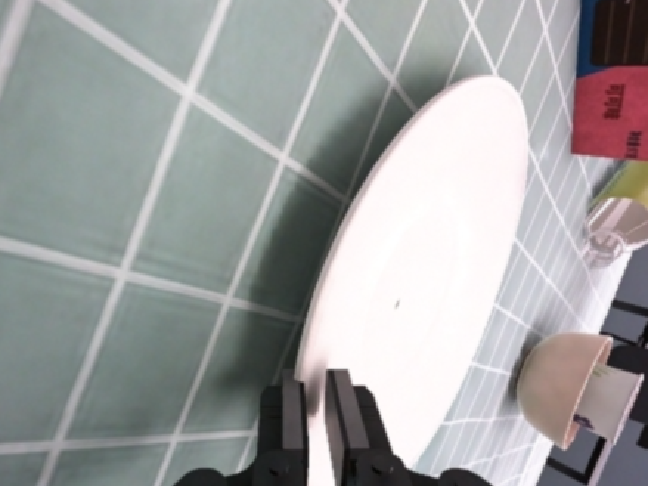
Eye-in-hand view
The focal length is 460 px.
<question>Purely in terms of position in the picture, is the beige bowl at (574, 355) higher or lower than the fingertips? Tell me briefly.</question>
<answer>In the picture, the beige bowl at (574, 355) appears higher than the fingertips.</answer>
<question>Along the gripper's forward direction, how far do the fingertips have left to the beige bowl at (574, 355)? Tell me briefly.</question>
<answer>Around 227 mm forward.</answer>
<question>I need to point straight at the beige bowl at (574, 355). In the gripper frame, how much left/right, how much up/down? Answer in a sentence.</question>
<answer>It's 259 mm right and 135 mm down in the gripper's frame.</answer>
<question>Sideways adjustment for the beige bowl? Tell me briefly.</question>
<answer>Should be 259 mm right.</answer>
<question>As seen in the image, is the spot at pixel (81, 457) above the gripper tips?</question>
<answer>No.</answer>
